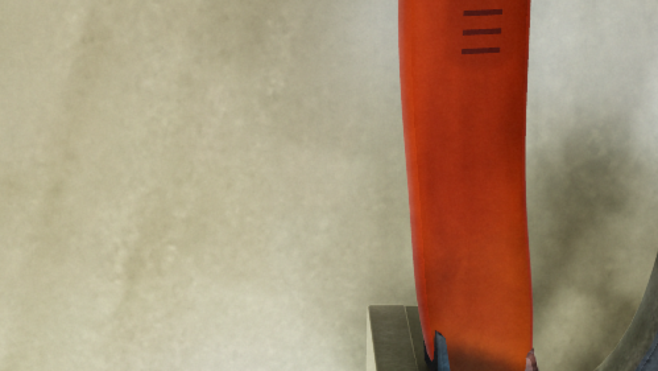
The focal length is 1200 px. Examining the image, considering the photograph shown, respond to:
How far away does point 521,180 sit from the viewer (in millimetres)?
133

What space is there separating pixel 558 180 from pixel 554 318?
23mm

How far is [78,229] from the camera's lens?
0.17 m

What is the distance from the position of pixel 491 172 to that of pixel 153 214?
6.0 cm

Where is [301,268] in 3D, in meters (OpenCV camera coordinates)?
(-0.004, 0.012, 0.176)

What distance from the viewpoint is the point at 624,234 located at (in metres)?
0.17

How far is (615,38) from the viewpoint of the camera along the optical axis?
0.530 feet

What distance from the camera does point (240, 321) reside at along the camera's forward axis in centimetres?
17.9

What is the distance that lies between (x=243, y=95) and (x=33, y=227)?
0.04 metres

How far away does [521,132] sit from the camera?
0.13 metres

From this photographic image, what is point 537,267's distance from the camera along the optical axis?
175mm

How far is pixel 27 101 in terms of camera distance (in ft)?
0.54

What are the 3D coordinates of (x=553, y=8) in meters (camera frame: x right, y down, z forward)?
(0.030, -0.024, 0.160)

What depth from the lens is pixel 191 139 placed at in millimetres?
168

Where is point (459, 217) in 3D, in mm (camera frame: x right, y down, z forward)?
(14, 4, 132)
